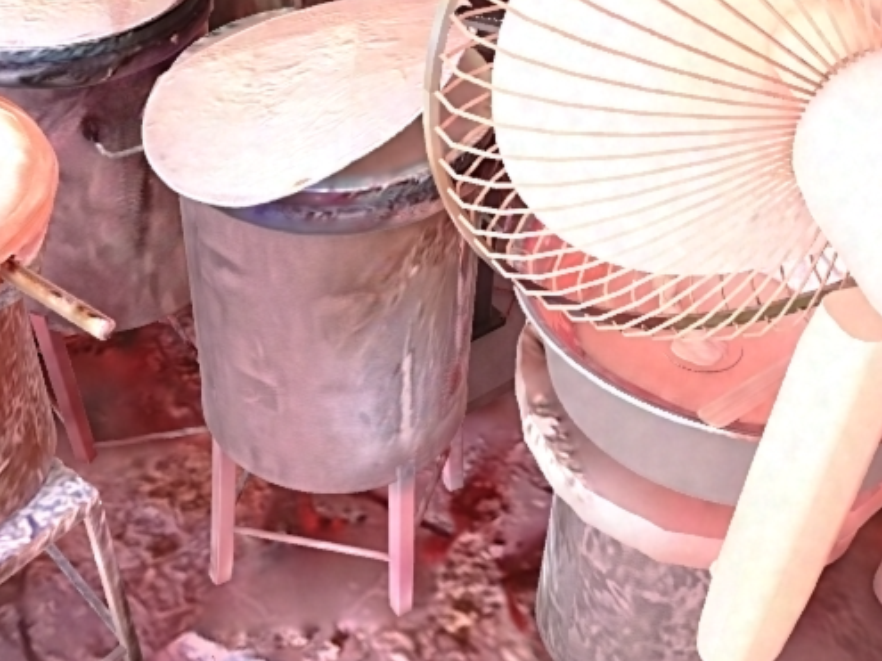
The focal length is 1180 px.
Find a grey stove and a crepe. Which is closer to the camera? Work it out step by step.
Grey stove: pixel (334, 407), depth ≈ 144.1 cm
Crepe: pixel (209, 136), depth ≈ 125.4 cm
Depths: 125.4 < 144.1
Answer: crepe
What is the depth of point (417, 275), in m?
1.341
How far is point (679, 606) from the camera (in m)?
1.454
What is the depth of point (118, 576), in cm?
146.9
